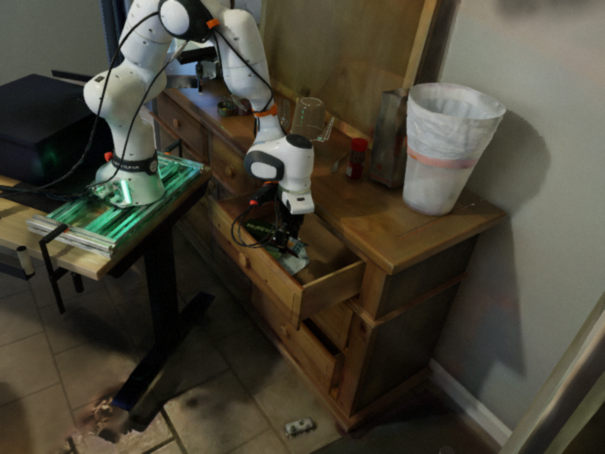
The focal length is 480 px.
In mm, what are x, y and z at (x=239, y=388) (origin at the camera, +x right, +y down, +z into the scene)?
(-247, 635, 1879)

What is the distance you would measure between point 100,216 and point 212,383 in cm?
86.2

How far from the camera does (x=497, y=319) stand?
1632 millimetres

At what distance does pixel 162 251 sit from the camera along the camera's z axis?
155.4 centimetres

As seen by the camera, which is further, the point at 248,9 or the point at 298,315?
the point at 248,9

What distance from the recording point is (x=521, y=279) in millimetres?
1507

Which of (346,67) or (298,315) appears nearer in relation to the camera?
(298,315)

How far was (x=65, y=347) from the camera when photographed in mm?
1959

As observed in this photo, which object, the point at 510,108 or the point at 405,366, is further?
the point at 405,366

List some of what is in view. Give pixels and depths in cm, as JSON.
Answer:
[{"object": "clear container", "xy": [307, 121], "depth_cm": 169.3}, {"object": "white bin liner", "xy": [436, 136], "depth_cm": 123.5}, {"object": "drawer", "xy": [180, 117], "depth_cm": 214.7}]

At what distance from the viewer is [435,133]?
1.229 meters

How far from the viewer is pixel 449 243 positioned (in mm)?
1327

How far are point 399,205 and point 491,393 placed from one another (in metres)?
0.850

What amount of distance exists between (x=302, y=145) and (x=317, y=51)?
2.576 ft

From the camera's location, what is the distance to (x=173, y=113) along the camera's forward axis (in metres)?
2.199

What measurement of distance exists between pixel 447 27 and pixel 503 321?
973 millimetres

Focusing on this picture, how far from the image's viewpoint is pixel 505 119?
1394 millimetres

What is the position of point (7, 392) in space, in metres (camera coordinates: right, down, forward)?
(-1.096, 0.616, 1.772)
